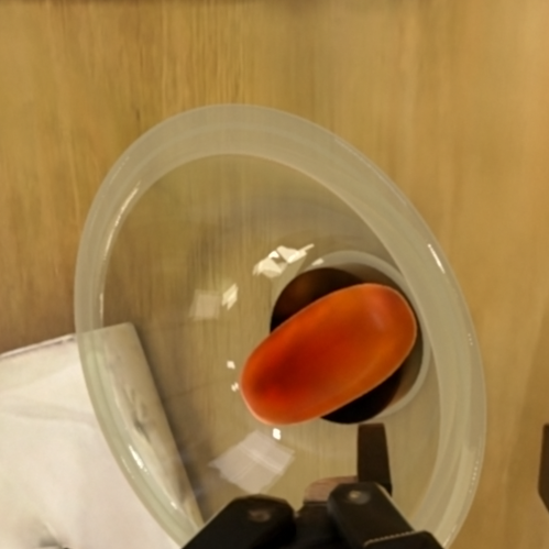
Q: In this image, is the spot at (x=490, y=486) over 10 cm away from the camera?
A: yes
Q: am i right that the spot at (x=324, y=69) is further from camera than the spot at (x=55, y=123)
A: no
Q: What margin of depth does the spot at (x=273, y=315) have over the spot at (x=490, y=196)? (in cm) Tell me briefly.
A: 4.2 cm.
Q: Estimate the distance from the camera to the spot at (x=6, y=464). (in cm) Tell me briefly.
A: Close to 39.6 cm.
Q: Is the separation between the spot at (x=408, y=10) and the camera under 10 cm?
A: no
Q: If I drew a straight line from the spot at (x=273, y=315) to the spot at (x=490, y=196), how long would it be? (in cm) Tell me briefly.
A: It's about 10.1 cm.
